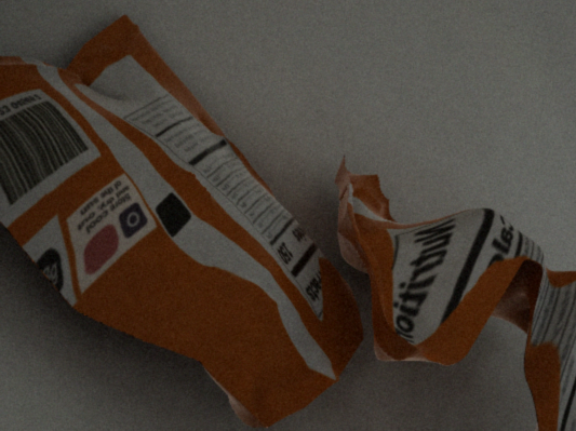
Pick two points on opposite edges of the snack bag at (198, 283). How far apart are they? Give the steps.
Physical size ≈ 13.7 cm
Endpoints: (13, 56), (301, 409)
Size in the image = √((301 − 13)² + (409 − 56)²) = 456 px
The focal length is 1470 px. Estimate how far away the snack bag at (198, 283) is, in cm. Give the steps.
Depth = focal length × physical size ÷ size in the image = 1470 × 13.7 ÷ 456 = 44.2 cm
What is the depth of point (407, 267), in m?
0.474
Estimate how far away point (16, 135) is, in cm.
42.1
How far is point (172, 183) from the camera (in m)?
0.450
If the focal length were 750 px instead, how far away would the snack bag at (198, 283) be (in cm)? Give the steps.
Depth = focal length × physical size ÷ size in the image = 750 × 13.7 ÷ 456 = 22.5 cm
